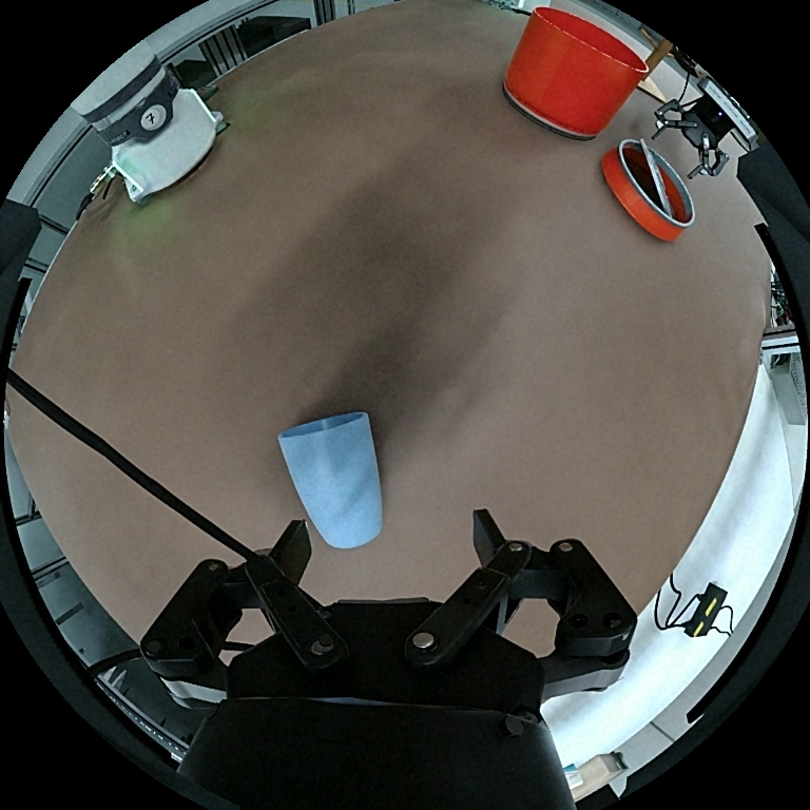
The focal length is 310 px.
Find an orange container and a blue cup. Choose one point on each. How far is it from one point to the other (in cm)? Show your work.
Orange container: at (555, 91), depth ≈ 22.6 cm
Blue cup: at (353, 492), depth ≈ 23.0 cm
Offset in the image plane ≈ 54.7 cm
Depth offset = 23.0 - 22.6 = 0.4 cm
Total distance = sqrt(offset in the image plane^2 + depth offset^2) = sqrt(54.7^2 + 0.4^2) = 54.7 cm
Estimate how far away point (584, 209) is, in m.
0.31
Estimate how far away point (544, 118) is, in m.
0.28
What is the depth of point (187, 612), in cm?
6.5
